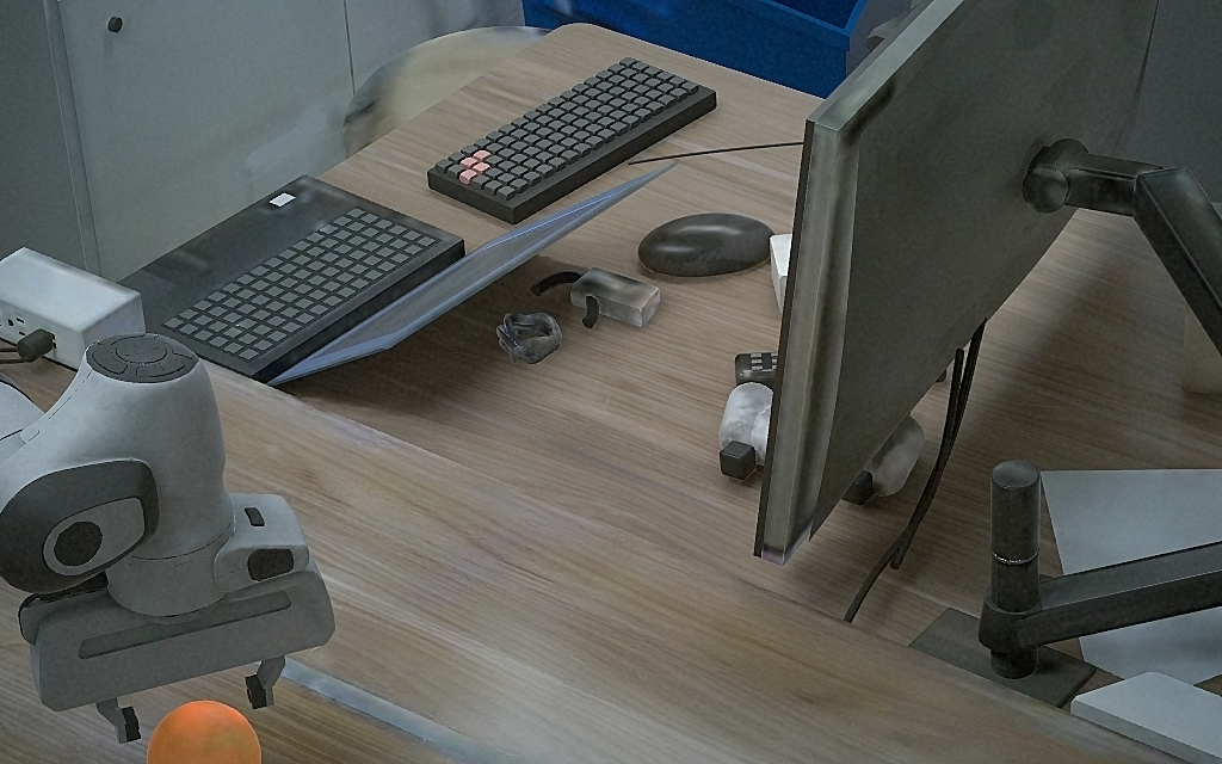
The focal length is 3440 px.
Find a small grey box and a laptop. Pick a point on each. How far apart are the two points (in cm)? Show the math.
Small grey box: pixel (630, 299), depth ≈ 294.0 cm
Laptop: pixel (285, 279), depth ≈ 299.5 cm
Difference in the image plane ≈ 30.1 cm
Depth difference = 299.5 - 294.0 = 5.5 cm
Straight-line distance = √(difference in the image plane² + depth difference²) = √(30.1² + 5.5²) = 30.6 cm
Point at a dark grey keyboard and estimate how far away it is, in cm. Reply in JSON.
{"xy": [609, 130], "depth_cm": 317.0}
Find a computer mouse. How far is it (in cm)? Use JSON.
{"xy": [704, 247], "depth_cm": 298.6}
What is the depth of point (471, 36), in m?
4.13
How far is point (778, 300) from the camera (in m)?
2.95
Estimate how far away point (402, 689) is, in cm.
245.5
